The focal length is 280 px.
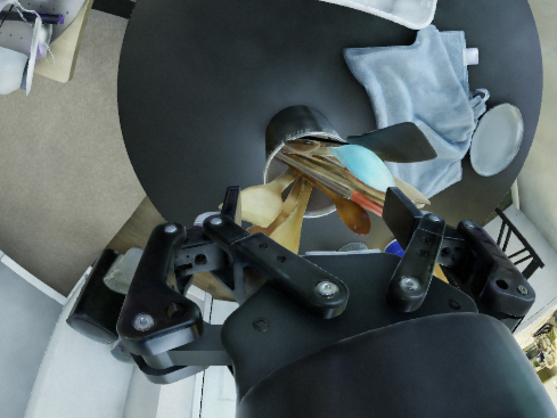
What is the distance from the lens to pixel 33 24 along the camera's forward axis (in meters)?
0.317

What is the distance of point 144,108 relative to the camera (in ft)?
1.510

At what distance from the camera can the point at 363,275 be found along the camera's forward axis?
0.287 ft

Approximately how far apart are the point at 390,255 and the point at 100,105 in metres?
1.476

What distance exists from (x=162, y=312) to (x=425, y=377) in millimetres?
64

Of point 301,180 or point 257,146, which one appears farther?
point 257,146

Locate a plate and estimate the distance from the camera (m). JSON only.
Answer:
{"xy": [490, 150], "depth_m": 0.558}

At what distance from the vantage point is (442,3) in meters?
0.357

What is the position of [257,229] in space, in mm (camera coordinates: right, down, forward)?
(-28, 28, 379)

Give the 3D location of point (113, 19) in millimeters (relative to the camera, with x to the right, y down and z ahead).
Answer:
(-726, -844, 872)

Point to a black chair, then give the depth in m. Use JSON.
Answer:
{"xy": [531, 268], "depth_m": 0.787}

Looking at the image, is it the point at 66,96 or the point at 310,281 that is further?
the point at 66,96

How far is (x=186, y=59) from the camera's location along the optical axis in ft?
1.359

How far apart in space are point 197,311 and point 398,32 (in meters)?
0.537

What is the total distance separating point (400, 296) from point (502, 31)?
687 millimetres

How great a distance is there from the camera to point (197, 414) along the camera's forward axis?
1322mm

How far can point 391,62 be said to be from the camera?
417mm

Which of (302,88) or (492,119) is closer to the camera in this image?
(302,88)

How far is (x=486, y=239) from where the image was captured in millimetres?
99
